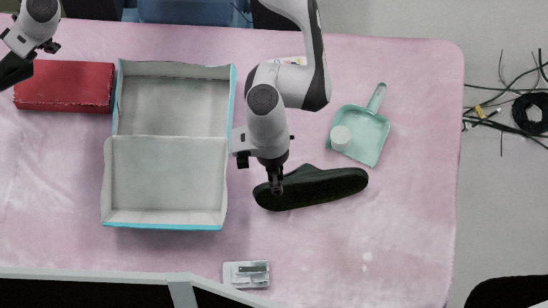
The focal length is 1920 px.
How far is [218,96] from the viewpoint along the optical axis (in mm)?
4666

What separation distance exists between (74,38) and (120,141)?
35.3cm

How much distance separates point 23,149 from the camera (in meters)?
4.642

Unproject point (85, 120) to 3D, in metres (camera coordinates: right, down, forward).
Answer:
(-0.456, -0.080, 4.663)

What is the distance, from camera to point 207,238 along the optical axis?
454.2 centimetres

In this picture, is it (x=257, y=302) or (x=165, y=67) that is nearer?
(x=257, y=302)

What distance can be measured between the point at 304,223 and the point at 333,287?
173 millimetres

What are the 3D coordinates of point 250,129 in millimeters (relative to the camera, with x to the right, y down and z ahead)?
(-50, -53, 4147)

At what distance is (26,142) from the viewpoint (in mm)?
4648

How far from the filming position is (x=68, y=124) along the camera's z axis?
15.300 ft

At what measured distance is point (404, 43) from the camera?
470.2cm

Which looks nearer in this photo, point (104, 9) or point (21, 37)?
point (21, 37)

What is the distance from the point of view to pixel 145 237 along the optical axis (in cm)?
454.8

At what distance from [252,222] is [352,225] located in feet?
0.775

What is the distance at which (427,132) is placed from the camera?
15.144ft

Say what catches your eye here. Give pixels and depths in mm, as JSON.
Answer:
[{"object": "open shoebox", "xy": [156, 177], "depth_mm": 4550}, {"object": "green dustpan", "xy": [362, 122], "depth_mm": 4626}, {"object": "red rectangular block", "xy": [83, 82], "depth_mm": 4646}, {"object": "black slipper", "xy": [297, 192], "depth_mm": 4503}]

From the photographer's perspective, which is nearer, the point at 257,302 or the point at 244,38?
the point at 257,302

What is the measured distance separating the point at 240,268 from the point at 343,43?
634 millimetres
